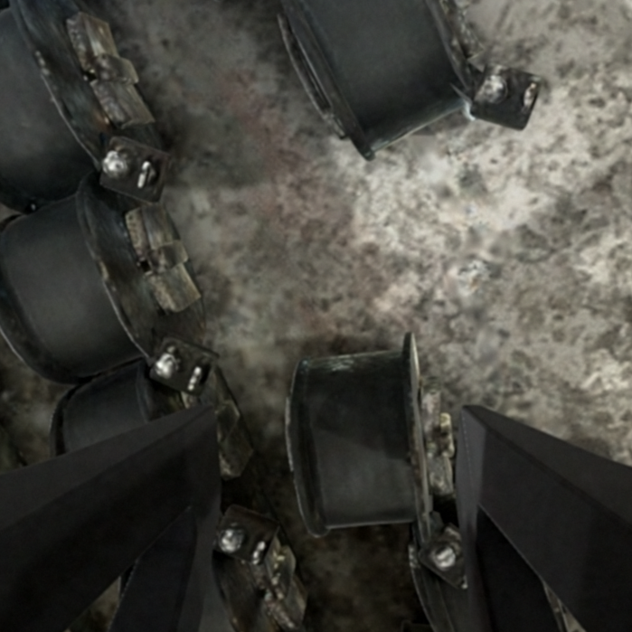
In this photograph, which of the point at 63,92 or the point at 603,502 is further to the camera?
the point at 63,92

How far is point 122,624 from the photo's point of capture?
0.242ft

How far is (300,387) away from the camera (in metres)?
0.11

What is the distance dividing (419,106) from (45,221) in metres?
0.06

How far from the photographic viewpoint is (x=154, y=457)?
0.213ft

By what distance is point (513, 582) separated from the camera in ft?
0.24

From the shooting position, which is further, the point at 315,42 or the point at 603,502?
the point at 315,42

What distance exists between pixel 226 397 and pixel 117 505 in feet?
0.25

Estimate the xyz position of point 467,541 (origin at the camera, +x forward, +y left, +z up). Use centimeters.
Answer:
(8.3, -1.9, -2.8)

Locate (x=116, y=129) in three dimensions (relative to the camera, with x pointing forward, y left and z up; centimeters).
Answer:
(11.0, 3.2, 3.0)

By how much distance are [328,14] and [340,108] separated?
0.01 m

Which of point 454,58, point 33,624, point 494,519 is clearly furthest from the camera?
point 454,58

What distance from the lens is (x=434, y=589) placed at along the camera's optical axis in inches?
4.29

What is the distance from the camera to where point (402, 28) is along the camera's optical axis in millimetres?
95

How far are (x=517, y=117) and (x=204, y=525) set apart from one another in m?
0.07

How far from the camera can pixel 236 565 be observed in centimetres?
11.7

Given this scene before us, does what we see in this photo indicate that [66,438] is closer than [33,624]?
No

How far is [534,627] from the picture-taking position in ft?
0.23

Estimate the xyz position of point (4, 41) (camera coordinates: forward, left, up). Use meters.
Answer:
(0.101, 0.046, 0.040)

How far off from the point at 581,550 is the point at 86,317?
83 mm

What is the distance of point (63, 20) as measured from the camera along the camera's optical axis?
0.355 feet

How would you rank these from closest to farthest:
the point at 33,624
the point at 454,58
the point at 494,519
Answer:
the point at 33,624, the point at 494,519, the point at 454,58
